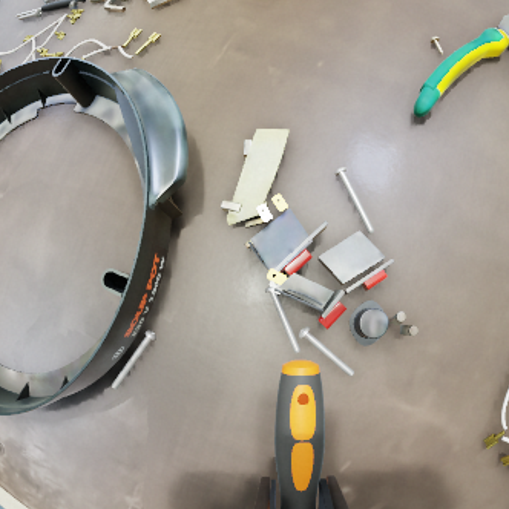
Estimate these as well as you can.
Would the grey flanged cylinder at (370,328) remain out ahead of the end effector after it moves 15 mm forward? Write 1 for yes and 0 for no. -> 1
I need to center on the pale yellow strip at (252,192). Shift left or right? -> left
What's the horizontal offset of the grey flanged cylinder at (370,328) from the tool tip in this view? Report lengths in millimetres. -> right 36 mm
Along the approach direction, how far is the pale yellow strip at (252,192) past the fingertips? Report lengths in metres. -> 0.039 m
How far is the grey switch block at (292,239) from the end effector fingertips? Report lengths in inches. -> 5.0 in
